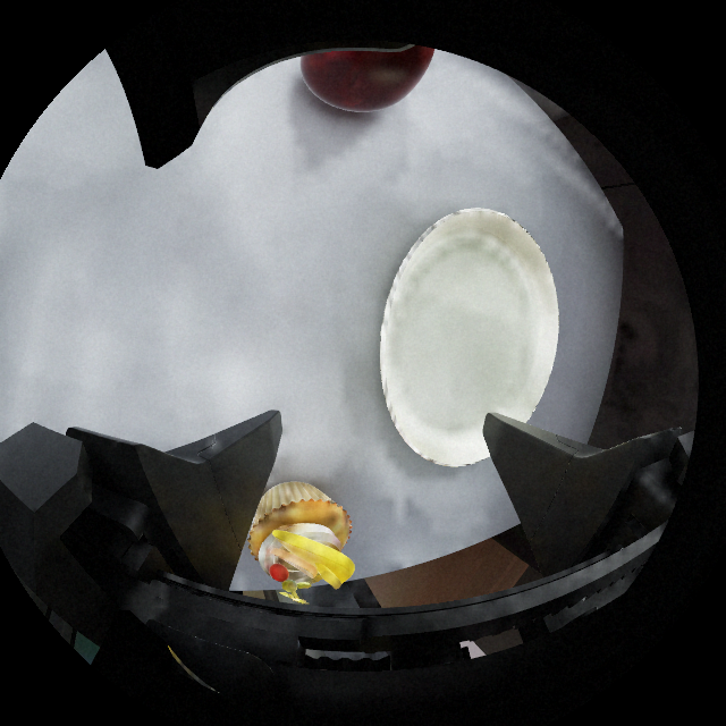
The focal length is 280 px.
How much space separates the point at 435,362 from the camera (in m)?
0.20

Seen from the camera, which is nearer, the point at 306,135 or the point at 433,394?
the point at 306,135

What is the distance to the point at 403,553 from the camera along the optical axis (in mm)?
244

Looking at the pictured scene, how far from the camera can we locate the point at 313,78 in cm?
9.8

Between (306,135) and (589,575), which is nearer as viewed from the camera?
(589,575)

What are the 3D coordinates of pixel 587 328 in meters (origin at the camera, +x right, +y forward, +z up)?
(0.326, 0.315, 0.050)

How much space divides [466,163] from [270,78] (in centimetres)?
16.3

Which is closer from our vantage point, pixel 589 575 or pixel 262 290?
pixel 589 575

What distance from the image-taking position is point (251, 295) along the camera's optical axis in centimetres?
14.2

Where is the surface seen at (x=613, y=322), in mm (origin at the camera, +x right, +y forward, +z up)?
(469, 374, 76)

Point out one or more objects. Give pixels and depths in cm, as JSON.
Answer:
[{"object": "white plate", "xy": [486, 355], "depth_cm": 22.0}, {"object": "cupcake", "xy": [306, 540], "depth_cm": 11.9}]

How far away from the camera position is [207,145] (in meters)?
0.11

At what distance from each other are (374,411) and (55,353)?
0.713ft

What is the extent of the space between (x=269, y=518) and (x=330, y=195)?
0.19m

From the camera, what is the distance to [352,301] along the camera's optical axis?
0.546 feet

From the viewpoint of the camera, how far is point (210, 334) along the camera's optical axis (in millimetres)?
137

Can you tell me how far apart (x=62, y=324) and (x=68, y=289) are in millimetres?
21

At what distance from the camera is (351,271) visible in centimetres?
16.2
